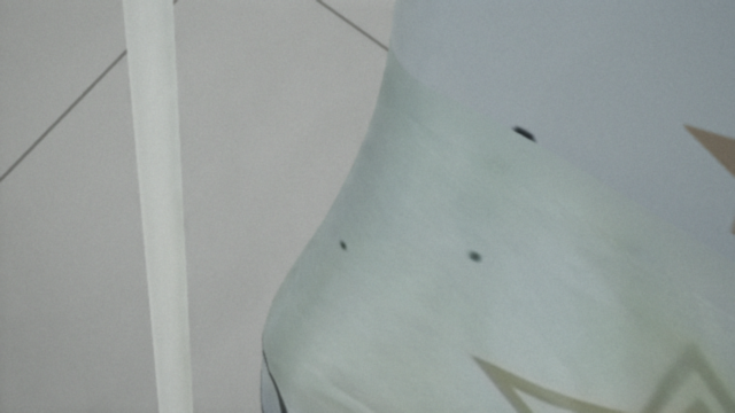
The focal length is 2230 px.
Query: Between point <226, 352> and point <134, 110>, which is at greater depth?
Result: Point <226, 352>
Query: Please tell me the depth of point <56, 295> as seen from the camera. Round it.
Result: 234 centimetres
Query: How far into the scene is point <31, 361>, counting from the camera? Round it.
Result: 231 centimetres
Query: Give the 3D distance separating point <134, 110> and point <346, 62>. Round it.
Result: 144 centimetres
